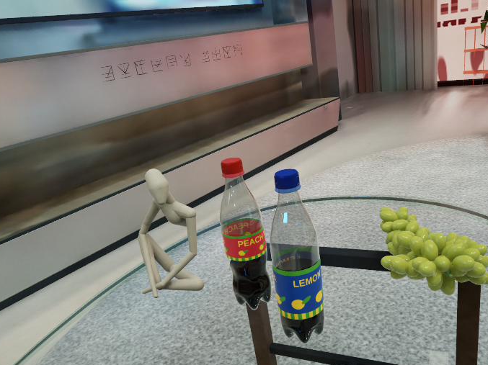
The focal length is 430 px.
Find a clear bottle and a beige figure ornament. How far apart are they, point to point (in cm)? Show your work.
Clear bottle: pixel (297, 291), depth ≈ 53.0 cm
Beige figure ornament: pixel (187, 215), depth ≈ 69.6 cm
Difference in the image plane ≈ 19.0 cm
Depth difference = 69.6 - 53.0 = 16.6 cm
Distance = √(difference in the image plane² + depth difference²) = √(19.0² + 16.6²) = 25.2 cm
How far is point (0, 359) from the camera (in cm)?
127.6
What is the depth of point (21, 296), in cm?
159.3
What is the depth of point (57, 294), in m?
1.60
